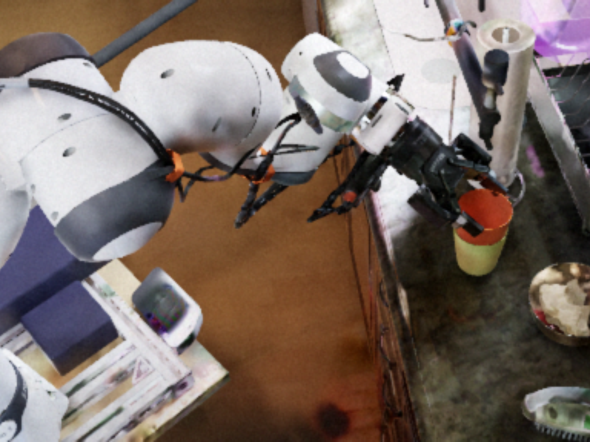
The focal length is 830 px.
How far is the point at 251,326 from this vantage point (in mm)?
2302

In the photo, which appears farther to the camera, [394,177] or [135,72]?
[394,177]

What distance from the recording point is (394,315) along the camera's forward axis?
1195 mm

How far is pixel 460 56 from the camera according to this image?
1068 mm

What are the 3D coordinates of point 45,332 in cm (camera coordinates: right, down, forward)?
(-38.4, 17.1, 128.1)

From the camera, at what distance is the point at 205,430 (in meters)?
2.106

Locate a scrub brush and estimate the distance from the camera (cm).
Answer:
[563,407], 103.9 cm

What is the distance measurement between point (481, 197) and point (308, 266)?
1.272 meters

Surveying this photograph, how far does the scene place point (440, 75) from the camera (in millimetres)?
1848

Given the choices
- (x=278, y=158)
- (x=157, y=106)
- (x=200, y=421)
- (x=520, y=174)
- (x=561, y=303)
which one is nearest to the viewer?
(x=157, y=106)

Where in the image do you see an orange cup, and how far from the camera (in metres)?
[486, 204], 1.188 metres

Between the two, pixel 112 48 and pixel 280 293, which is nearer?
pixel 112 48

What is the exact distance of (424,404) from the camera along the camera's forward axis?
109.2 cm

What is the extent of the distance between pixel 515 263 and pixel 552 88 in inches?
15.11

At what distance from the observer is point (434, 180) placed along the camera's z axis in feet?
3.670

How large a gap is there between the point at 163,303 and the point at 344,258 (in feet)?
3.743

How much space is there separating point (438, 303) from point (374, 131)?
28.4cm

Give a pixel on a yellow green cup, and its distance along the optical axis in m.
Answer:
(481, 258), 1.172 m

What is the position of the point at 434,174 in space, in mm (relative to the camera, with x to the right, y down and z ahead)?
(188, -63, 1122)

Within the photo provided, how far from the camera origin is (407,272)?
1.234 meters
